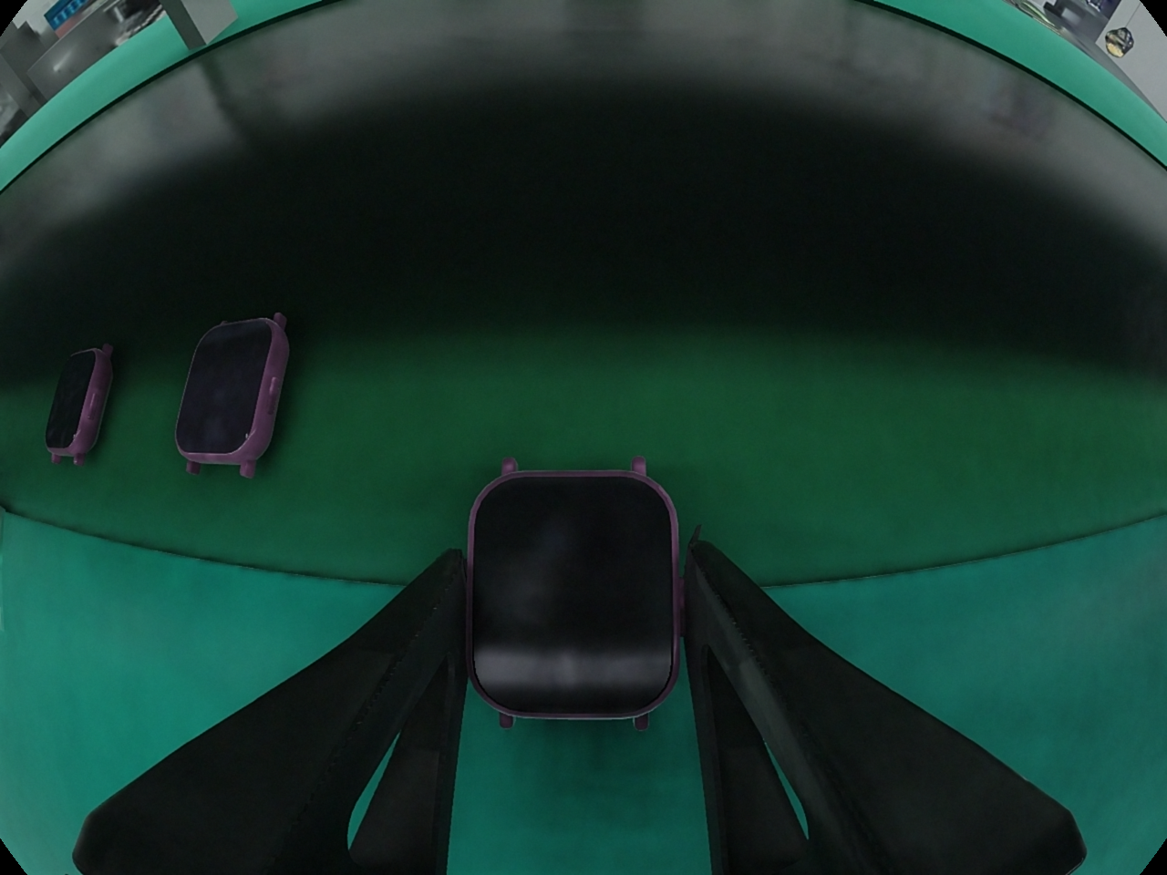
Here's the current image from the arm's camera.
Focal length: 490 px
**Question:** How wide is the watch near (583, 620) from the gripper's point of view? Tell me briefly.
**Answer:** About 1.5 inches across.

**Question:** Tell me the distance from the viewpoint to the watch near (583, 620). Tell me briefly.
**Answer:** Maybe 3.1 inches.

